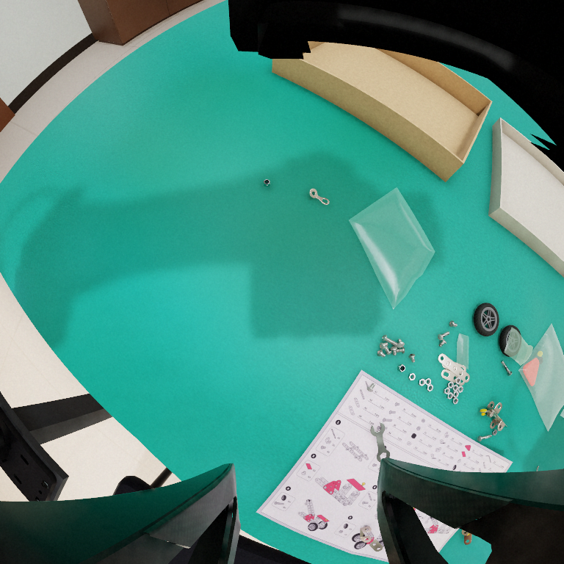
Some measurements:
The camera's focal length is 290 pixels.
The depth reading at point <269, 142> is 290 mm.
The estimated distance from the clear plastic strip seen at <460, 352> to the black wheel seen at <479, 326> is 34 mm.
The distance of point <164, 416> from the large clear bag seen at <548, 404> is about 450 mm.
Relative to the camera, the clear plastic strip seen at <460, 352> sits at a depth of 245 mm.
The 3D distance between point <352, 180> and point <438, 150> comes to 109 mm.
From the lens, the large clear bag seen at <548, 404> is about 231 mm away.
